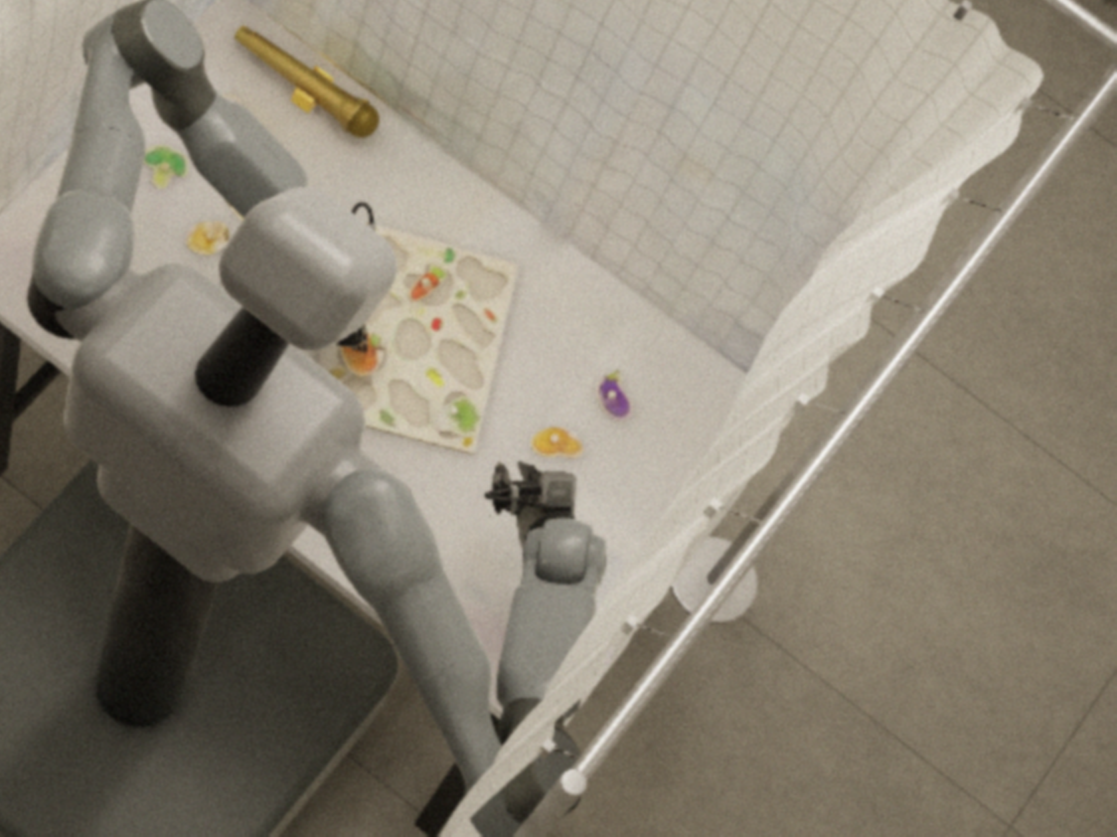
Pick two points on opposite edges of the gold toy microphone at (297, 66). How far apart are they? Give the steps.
Actual size ≈ 22.2 cm
Opposite edges: (256, 31), (373, 131)
Apparent size = √((373 - 256)² + (131 - 31)²) = 154 px
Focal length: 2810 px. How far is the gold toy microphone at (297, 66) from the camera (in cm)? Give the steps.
Depth = focal length · actual size / apparent size = 2810 · 22.2 / 154 = 405.1 cm
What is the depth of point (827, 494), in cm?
469.9
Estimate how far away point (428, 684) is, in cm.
307.3
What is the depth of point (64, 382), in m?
4.52
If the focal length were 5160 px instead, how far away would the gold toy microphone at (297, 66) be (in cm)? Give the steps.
Depth = focal length · actual size / apparent size = 5160 · 22.2 / 154 = 743.8 cm
